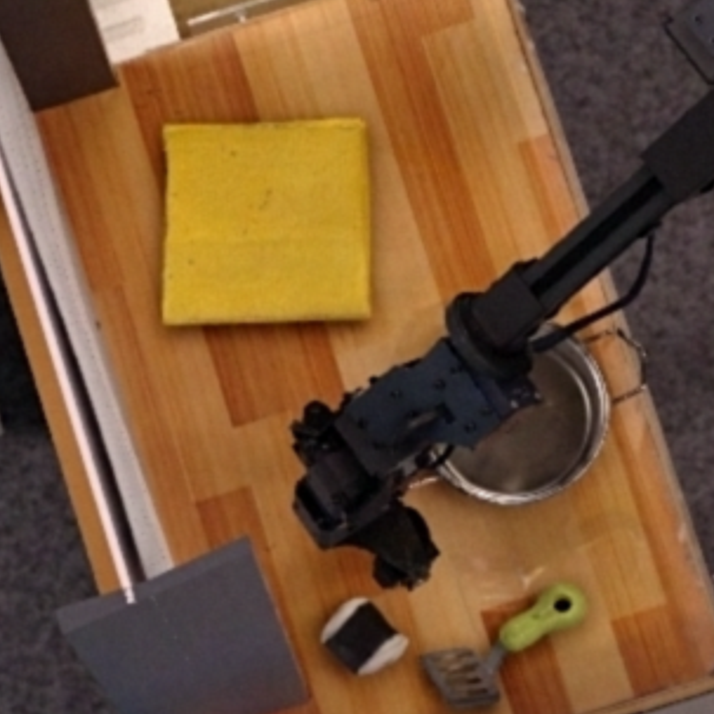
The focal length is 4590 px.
Input: distance camera the yellow cloth at column 307, row 258
Output: 233 centimetres.
Input: Tell me if the spot at column 635, row 693 is nearer to the camera than 340 centimetres. Answer yes or no.
Output: Yes.
Input: what is distance of the spot at column 606, row 524 to the camera
Output: 230 centimetres.
Input: distance between the yellow cloth at column 307, row 258 and the spot at column 533, row 613?
Output: 22 centimetres.
Input: Estimate the distance from the camera to the spot at column 533, row 613.
Output: 228 centimetres.
Input: what is distance of the spot at column 156, row 50 to the camera
Output: 236 centimetres.
